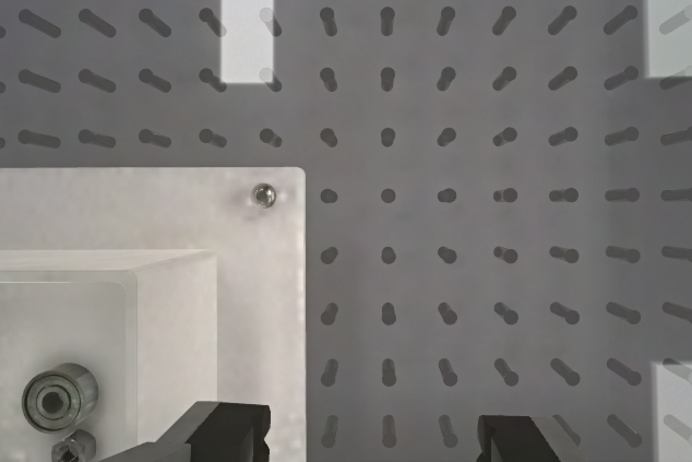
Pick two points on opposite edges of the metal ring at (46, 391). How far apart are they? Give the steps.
True span ≈ 2.3 cm
Edges: (46, 370), (74, 425)
Span in pixels = sqrt((74 - 46)^2 + (425 - 370)^2) = 62 px
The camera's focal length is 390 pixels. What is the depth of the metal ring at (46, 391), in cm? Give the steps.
Distance from the camera = focal length * true span / span in pixels = 390 * 2.3 / 62 = 14.5 cm
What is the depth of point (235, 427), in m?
0.07
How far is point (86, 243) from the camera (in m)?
0.16
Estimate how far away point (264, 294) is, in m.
0.16
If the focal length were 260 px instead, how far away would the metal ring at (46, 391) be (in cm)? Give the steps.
Distance from the camera = focal length * true span / span in pixels = 260 * 2.3 / 62 = 9.6 cm
